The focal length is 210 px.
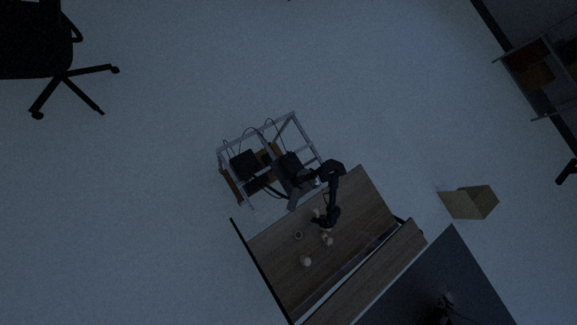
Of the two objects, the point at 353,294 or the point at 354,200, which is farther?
the point at 354,200

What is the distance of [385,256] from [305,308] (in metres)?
0.473

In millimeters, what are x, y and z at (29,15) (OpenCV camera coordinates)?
(-1469, -833, 1216)

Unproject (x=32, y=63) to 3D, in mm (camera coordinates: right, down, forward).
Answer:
(-1397, -540, 1170)

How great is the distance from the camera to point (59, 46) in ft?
4.014

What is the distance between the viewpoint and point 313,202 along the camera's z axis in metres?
1.180

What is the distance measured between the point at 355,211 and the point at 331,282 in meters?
0.395

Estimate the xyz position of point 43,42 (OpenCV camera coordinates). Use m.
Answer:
(-1.377, -0.675, 1.206)

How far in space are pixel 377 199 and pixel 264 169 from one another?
2.311ft

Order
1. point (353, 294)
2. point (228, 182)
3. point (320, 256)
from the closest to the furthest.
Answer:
1. point (353, 294)
2. point (320, 256)
3. point (228, 182)

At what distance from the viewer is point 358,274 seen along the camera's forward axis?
1023mm

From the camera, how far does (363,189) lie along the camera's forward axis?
1280mm

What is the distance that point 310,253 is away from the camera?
1117mm

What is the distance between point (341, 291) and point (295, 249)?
0.914ft

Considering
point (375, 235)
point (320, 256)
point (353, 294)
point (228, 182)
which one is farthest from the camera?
point (228, 182)

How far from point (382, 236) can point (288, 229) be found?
571 millimetres

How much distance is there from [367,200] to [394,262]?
1.123 feet

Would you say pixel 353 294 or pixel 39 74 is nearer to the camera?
pixel 353 294

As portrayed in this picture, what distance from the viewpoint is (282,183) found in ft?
3.750

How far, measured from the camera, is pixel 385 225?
1.270 metres

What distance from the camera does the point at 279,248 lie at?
3.541 feet

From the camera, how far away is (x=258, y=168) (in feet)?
4.560

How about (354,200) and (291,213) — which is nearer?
(291,213)
